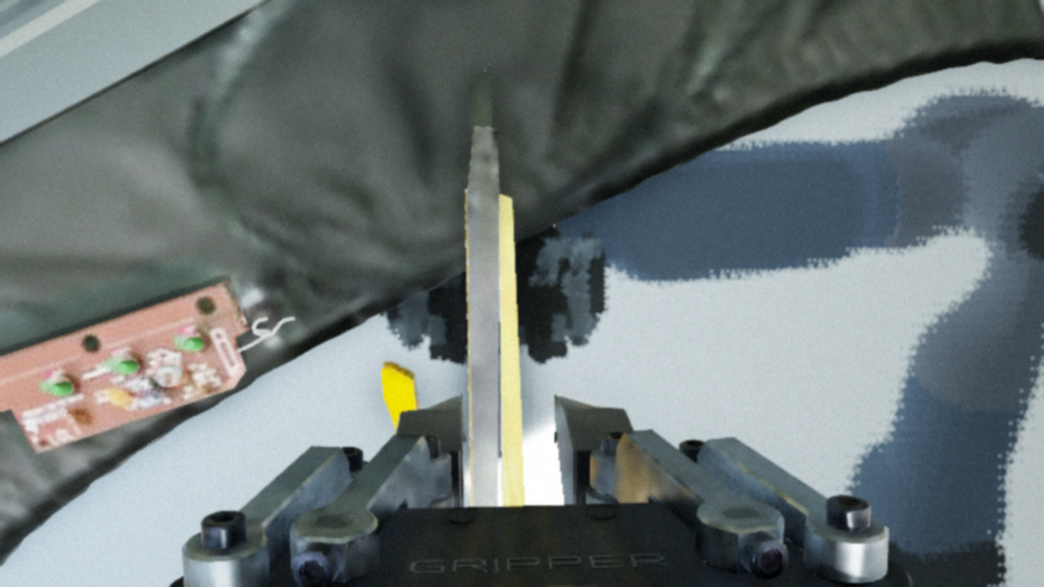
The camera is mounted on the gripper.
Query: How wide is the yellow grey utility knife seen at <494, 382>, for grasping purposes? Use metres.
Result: 0.013m
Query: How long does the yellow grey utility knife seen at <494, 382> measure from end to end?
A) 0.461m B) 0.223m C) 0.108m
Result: C)
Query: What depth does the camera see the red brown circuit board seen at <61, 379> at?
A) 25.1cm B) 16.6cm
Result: A)
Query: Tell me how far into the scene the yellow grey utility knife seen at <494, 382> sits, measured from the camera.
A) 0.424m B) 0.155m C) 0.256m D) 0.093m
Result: C)
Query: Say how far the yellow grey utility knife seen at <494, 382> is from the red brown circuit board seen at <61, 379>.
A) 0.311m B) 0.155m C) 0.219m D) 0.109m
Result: D)
